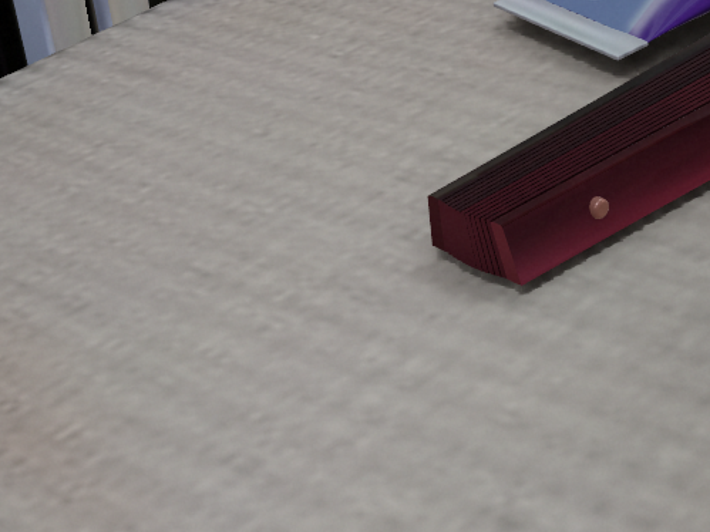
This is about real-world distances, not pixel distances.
* **point-to-point distance the spot at x=239, y=218–the spot at x=53, y=194:** 5 centimetres
* **point-to-point distance the spot at x=639, y=32–the spot at x=457, y=63:** 5 centimetres
* **point-to-point distance the spot at x=189, y=458–the spot at x=33, y=86:** 18 centimetres
* **the spot at x=239, y=218 range from camera:** 35 centimetres
* **the spot at x=356, y=30 observed depth:** 44 centimetres
* **the spot at x=33, y=86 distance from viewpoint:** 43 centimetres
* **depth to the spot at x=189, y=458:** 28 centimetres
* **viewer distance to the spot at x=639, y=32:** 40 centimetres
